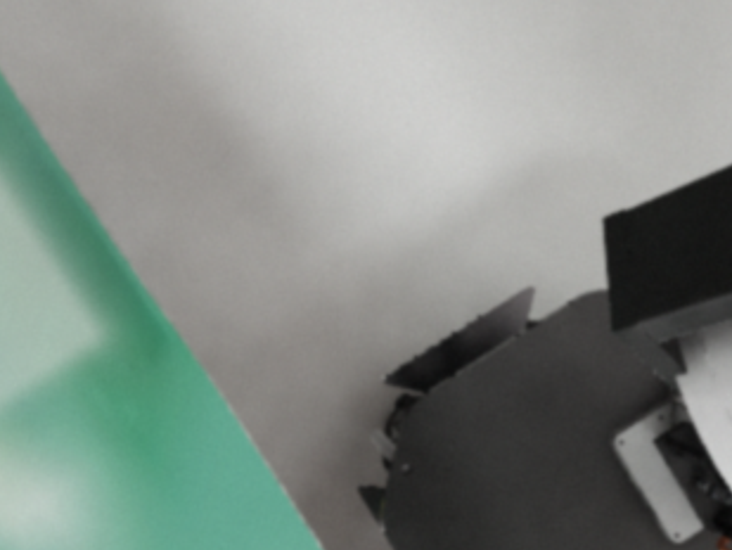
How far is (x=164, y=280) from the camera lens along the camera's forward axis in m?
1.25

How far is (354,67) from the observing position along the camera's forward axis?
130.7cm

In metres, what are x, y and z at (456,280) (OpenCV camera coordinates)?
(0.146, 0.012, 1.351)

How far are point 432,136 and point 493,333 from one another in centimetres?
35.1

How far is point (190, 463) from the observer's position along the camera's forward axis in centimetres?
53.3

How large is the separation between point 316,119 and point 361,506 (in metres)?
0.67

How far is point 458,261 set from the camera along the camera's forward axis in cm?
135.1

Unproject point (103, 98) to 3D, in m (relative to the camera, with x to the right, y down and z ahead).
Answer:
(-0.435, -0.292, 1.225)

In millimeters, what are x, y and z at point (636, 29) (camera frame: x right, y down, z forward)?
(440, -409, 1401)

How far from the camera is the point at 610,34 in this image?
4.567 feet

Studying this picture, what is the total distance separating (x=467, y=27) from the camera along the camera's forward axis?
134.4 cm

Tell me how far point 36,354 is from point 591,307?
75.1cm

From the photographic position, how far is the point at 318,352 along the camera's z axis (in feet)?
4.29

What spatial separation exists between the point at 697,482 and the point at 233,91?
34.59 inches

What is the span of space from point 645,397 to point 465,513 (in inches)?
11.07

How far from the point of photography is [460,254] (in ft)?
4.43

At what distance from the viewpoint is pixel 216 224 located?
126.8cm
